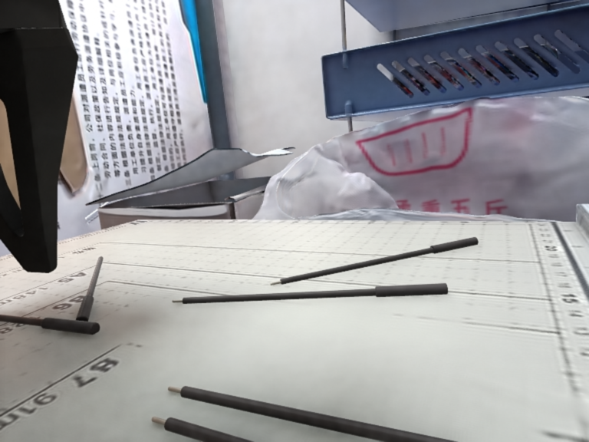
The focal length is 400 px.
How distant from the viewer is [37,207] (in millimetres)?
129

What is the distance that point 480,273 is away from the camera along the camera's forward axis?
0.139 meters

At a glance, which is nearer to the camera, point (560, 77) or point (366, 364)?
point (366, 364)

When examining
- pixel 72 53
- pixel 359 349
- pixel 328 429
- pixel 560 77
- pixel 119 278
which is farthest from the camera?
pixel 560 77

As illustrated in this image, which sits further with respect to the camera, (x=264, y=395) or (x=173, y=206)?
(x=173, y=206)

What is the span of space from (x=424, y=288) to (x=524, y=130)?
0.220 metres

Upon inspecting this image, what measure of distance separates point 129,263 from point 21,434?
0.121 m

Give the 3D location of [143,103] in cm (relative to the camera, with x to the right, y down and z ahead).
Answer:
(-20.9, -16.3, 55.1)

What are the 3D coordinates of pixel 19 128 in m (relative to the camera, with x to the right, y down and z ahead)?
(-0.081, -0.027, 0.118)

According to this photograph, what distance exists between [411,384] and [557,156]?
274 mm

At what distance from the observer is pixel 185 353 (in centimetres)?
10.5

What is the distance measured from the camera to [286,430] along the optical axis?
0.241ft

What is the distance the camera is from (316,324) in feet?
0.373

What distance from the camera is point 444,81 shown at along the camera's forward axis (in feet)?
1.086

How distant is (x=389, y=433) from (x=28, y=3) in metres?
0.139

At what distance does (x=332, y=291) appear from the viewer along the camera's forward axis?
0.131 m

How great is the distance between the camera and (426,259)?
159 mm
